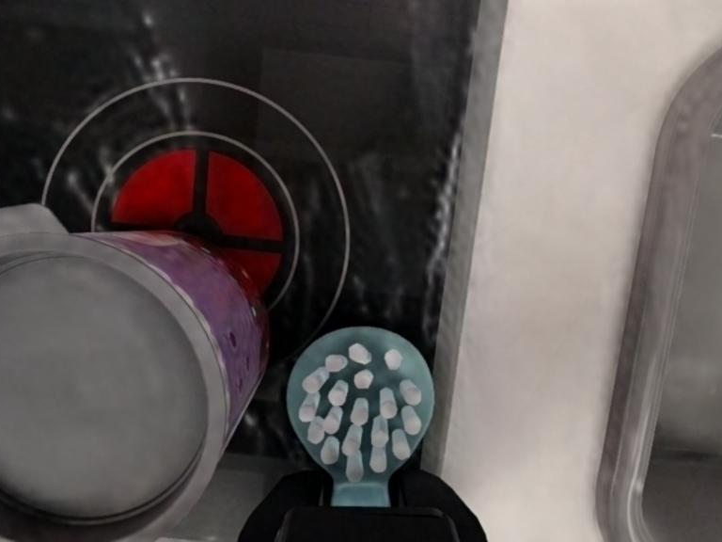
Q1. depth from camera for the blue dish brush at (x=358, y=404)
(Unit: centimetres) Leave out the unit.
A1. 12.6

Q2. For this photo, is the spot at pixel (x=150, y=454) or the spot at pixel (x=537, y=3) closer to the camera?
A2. spot at pixel (x=150, y=454)

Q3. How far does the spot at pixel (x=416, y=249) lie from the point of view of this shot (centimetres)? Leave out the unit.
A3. 14.3

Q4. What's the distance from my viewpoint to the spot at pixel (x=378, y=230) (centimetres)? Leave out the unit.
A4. 14.3

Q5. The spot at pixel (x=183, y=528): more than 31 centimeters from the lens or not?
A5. no

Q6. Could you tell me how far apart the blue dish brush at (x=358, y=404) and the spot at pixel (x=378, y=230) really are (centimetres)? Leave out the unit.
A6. 5.0

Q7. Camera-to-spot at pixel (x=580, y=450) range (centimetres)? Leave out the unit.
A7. 15.6

